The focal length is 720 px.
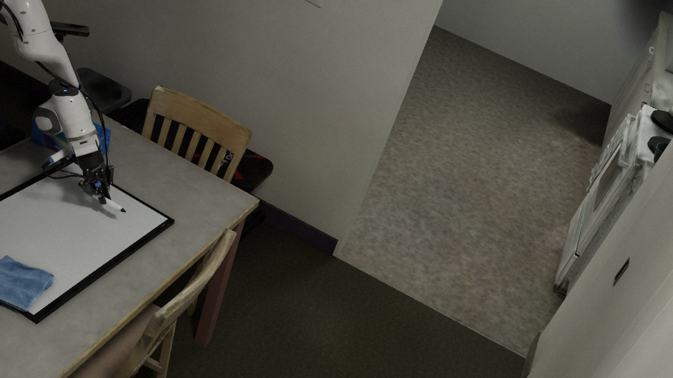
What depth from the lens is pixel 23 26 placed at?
1951 millimetres

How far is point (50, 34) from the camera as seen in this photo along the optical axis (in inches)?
79.18

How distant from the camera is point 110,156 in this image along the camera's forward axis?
98.33 inches

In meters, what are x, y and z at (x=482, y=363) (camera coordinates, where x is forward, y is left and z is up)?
(3.320, -0.674, -0.808)

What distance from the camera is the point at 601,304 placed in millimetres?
2503

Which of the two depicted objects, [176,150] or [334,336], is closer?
[176,150]

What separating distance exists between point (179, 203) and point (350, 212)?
1.217m

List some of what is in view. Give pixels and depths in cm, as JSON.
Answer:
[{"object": "chair", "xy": [179, 109], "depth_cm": 269.9}, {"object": "blue cloth", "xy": [16, 285], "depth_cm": 188.8}]

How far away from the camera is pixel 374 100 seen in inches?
123.83

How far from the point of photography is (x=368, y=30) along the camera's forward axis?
3.013 metres

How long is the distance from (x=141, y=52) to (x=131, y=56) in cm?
7.0

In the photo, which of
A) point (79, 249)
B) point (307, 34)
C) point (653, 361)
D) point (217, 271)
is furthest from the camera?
point (307, 34)

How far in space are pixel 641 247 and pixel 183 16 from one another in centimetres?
222.4

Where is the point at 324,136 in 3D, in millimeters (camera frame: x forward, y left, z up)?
(3331, 53, 243)

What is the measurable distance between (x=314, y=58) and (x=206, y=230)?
3.766 feet

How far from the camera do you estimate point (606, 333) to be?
2.248 meters

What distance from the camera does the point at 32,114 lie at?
12.570 feet

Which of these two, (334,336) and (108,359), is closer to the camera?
(108,359)
